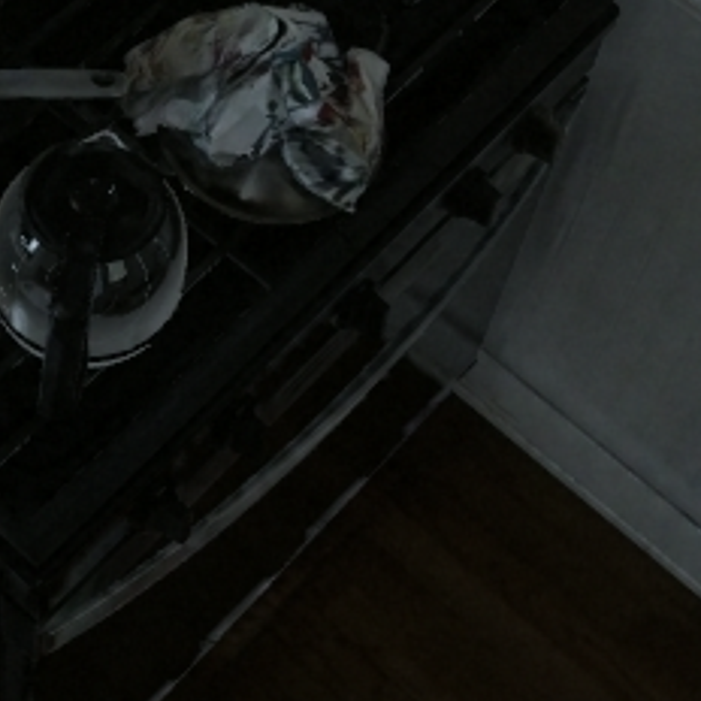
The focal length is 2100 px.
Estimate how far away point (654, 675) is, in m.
2.548
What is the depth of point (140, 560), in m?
1.795
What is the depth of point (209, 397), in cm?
163.4
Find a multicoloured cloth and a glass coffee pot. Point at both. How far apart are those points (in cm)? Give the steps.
Multicoloured cloth: pixel (261, 86), depth ≈ 167.7 cm
Glass coffee pot: pixel (95, 303), depth ≈ 154.3 cm
Gap in the image plane ≈ 20.0 cm
Depth gap = 167.7 − 154.3 = 13.4 cm
Straight-line distance = √(gap in the image plane² + depth gap²) = √(20.0² + 13.4²) = 24.1 cm
